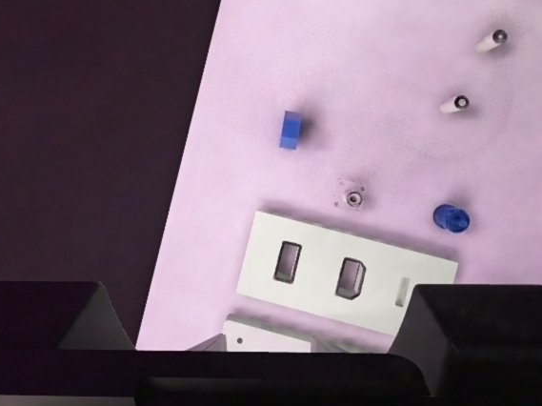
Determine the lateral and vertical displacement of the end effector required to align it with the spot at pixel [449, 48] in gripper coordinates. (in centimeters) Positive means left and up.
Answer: [-10.3, 10.1]
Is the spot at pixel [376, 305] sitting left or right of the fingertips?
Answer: right
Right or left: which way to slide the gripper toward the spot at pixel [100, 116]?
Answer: left
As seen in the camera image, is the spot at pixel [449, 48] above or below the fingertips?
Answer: above
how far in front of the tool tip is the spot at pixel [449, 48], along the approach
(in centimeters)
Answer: 11.7
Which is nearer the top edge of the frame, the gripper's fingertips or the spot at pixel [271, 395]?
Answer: the gripper's fingertips
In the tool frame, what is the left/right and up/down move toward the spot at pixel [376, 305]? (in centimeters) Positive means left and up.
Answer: [-6.1, -3.2]
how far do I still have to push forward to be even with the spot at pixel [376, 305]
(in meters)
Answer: 0.053
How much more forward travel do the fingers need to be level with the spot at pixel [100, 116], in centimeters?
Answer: 11.2
